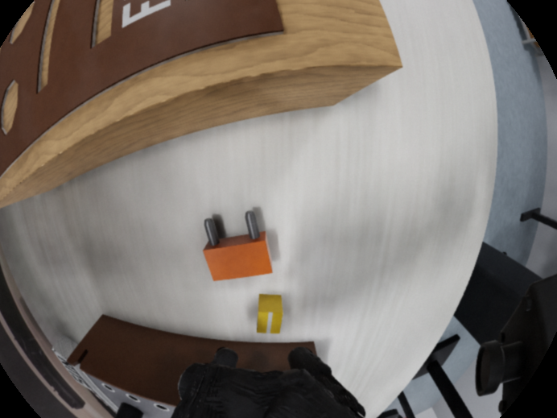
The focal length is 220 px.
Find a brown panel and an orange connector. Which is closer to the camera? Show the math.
Brown panel: at (236, 10), depth ≈ 4.3 cm
Orange connector: at (253, 252), depth ≈ 13.5 cm
Depths: 4.3 < 13.5
Answer: brown panel
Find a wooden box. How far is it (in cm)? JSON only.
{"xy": [348, 25], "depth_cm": 4.6}
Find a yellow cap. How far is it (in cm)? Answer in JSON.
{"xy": [274, 313], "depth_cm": 14.2}
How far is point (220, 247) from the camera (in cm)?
13.4
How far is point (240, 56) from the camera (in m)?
0.05
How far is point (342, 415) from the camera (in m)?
0.03
